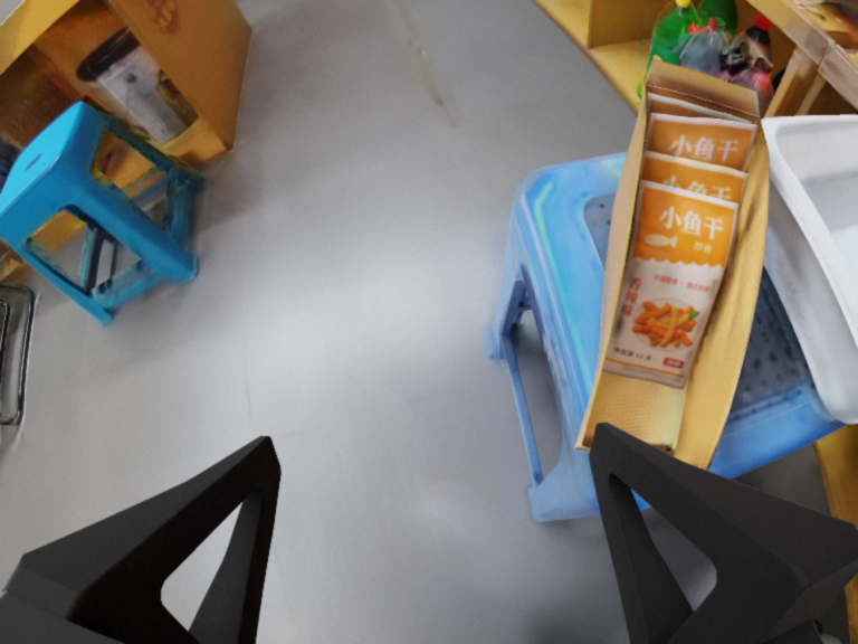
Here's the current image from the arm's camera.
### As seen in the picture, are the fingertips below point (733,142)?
Yes

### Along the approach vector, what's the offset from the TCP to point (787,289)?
Approximately 12.0 cm

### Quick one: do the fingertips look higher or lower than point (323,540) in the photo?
Higher

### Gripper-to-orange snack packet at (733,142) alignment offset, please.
Right 16.5 cm; up 9.0 cm

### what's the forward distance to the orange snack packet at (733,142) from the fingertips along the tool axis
Approximately 11.7 cm

